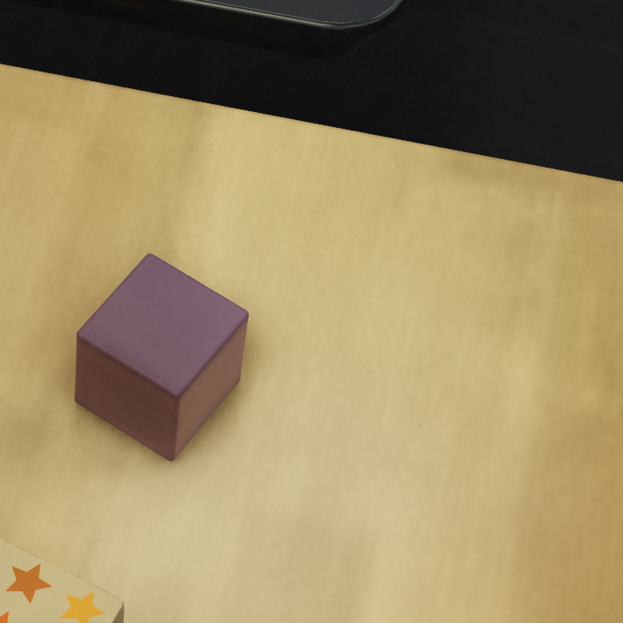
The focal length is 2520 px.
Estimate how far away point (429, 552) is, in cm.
50.7
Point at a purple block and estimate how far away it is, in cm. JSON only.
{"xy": [197, 341], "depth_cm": 50.3}
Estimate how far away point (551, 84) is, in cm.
152.9
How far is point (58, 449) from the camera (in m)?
0.52
